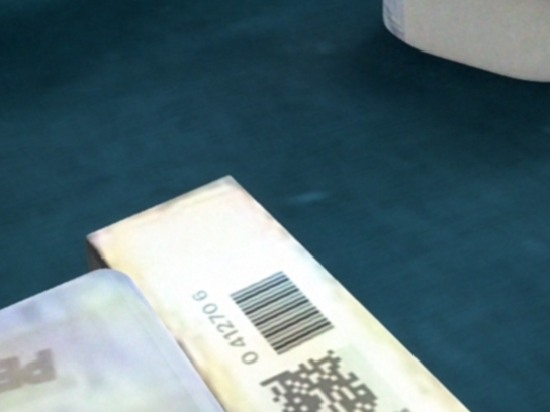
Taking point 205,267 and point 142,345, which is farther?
point 205,267

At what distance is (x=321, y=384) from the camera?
28.4 centimetres

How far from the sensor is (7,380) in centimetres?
25.3

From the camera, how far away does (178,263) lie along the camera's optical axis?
0.321 metres

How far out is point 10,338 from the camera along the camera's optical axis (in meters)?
0.263

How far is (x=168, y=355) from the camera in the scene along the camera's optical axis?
259mm

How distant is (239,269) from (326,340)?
3.7 centimetres

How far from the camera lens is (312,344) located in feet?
0.967

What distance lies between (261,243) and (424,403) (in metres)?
0.073

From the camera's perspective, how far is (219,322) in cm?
30.2

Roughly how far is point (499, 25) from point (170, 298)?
0.269 metres

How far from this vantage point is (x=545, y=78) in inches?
21.01

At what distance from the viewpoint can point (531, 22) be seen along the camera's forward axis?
511 mm

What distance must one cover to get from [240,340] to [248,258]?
0.109 feet

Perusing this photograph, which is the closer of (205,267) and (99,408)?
(99,408)

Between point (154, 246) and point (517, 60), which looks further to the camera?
point (517, 60)

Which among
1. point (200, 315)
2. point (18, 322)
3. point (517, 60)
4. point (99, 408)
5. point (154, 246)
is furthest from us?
point (517, 60)

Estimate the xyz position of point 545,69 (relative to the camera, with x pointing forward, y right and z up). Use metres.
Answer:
(0.529, 0.122, 0.062)

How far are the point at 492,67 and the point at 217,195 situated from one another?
0.770ft

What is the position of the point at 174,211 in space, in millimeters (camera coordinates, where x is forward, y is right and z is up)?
(341, -29, -2)

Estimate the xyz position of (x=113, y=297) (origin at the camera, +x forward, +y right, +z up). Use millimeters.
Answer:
(274, -38, -22)

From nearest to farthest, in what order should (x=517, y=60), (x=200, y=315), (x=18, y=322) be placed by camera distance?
(x=18, y=322) → (x=200, y=315) → (x=517, y=60)
